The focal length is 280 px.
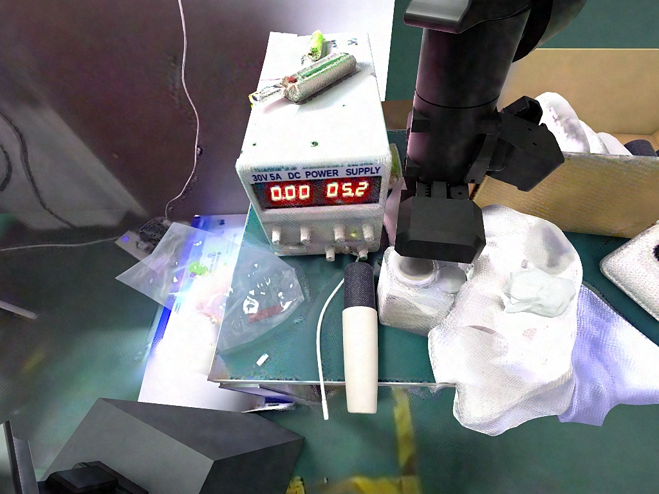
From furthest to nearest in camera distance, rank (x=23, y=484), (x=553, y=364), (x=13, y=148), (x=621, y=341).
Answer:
(x=13, y=148) → (x=621, y=341) → (x=553, y=364) → (x=23, y=484)

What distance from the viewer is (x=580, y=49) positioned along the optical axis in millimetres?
339

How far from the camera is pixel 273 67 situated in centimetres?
29.8

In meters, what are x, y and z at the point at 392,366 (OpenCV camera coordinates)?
(0.061, 0.116, 0.268)

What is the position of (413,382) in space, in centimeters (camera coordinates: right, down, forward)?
(7.9, 12.7, 26.0)

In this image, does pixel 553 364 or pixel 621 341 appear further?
pixel 621 341

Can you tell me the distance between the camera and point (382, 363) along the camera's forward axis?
0.271 meters

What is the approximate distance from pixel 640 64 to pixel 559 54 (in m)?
0.094

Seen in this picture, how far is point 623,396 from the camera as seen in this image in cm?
24.1

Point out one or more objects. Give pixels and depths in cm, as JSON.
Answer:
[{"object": "microphone", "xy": [364, 377], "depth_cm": 23.8}, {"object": "clear plastic bag", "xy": [254, 303], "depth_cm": 29.2}]

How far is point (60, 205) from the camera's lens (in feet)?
3.660

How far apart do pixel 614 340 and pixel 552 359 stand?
0.096 metres

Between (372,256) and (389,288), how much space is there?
0.332ft

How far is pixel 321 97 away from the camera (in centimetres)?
26.3

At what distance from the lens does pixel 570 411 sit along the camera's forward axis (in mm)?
237

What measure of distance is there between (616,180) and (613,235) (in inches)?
3.84

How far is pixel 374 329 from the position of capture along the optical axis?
26.2 centimetres

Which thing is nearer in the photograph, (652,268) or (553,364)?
(553,364)
